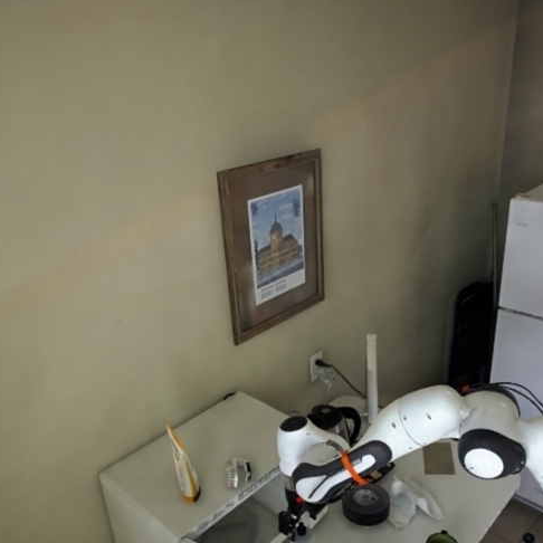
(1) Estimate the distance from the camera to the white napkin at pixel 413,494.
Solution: Approximately 5.5 feet
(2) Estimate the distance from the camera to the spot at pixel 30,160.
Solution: Approximately 4.1 feet
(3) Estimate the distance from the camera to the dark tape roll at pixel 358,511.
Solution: Approximately 5.4 feet
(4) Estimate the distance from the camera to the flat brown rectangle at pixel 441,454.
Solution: Approximately 6.4 feet
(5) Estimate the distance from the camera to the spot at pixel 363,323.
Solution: Approximately 7.8 feet
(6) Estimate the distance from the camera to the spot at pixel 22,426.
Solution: Approximately 4.4 feet
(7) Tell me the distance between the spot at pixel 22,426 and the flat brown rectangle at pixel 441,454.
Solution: Approximately 4.5 feet
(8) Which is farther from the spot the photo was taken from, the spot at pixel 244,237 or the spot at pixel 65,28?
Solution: The spot at pixel 244,237
